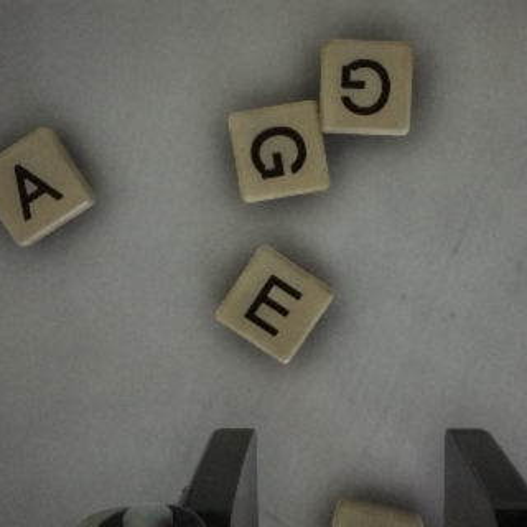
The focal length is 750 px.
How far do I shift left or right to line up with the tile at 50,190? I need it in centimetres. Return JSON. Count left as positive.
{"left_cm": 6.4}
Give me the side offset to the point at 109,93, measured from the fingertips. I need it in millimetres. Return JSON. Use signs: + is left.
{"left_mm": 52}
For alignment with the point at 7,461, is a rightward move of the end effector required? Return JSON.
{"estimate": false}
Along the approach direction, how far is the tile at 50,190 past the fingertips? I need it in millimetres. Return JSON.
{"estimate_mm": 39}
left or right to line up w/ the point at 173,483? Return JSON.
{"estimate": "left"}
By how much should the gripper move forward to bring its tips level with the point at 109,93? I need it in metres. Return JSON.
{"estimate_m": 0.044}
